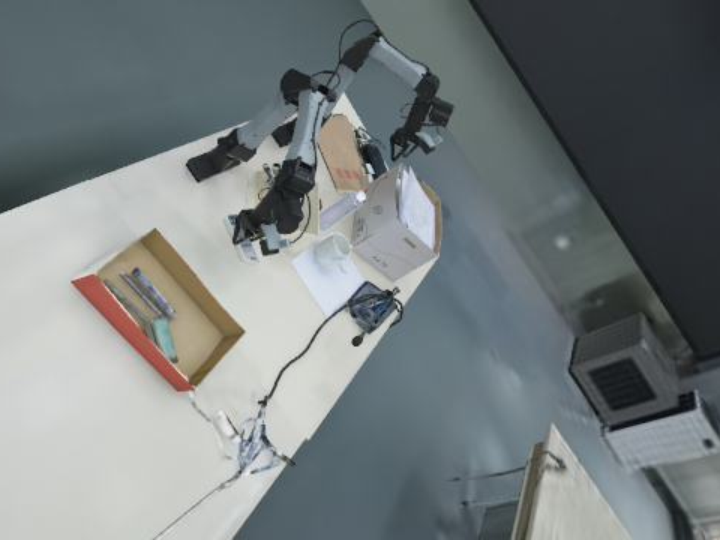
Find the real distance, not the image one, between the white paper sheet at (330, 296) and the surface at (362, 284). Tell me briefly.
Estimated: 19 centimetres.
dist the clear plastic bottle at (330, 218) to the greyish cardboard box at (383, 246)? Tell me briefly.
Best guess: 27 centimetres.
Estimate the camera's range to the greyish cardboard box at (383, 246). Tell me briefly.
The depth is 209 centimetres.
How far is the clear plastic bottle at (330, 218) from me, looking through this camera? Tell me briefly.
It's 189 centimetres away.
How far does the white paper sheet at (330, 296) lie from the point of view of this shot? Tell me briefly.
Its depth is about 190 centimetres.
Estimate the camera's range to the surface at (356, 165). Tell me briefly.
The camera is 239 centimetres from the surface at (356, 165).
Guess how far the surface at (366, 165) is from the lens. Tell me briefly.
Maybe 240 centimetres.
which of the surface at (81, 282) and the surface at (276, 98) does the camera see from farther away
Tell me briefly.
The surface at (276, 98), by depth.
